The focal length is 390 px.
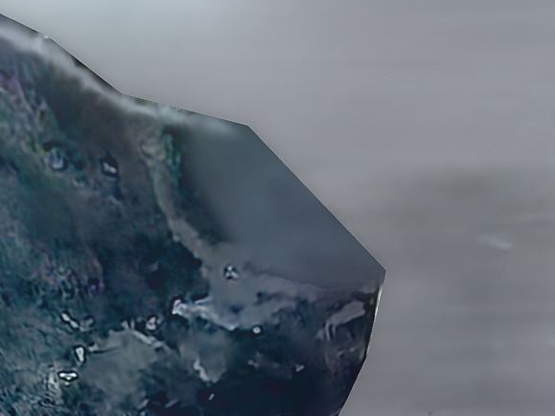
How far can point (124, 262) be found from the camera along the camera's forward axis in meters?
0.140

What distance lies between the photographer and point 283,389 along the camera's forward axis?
156 mm

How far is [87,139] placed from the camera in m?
0.127

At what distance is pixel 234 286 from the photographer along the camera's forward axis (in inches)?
5.63

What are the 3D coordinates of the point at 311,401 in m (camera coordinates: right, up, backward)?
(0.013, -0.077, -0.158)

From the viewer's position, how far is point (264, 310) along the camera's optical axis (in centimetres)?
14.6

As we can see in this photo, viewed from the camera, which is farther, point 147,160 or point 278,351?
point 278,351

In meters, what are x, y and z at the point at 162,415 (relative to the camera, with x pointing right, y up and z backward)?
(-0.046, -0.083, -0.160)

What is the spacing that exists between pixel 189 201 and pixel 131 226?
0.072 feet

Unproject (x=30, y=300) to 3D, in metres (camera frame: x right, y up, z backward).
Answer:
(-0.089, -0.033, -0.144)

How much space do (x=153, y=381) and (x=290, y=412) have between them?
0.056m

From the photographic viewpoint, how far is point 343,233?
5.44 inches

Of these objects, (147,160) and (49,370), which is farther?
(49,370)

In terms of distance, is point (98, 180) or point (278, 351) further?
point (278, 351)

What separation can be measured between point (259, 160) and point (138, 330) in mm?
78

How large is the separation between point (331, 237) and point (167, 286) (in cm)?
6.1

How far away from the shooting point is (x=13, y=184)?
131 mm

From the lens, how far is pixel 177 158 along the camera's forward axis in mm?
129

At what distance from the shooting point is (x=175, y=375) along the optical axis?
15.4 cm

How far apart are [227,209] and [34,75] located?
72 millimetres

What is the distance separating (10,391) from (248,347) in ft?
0.310
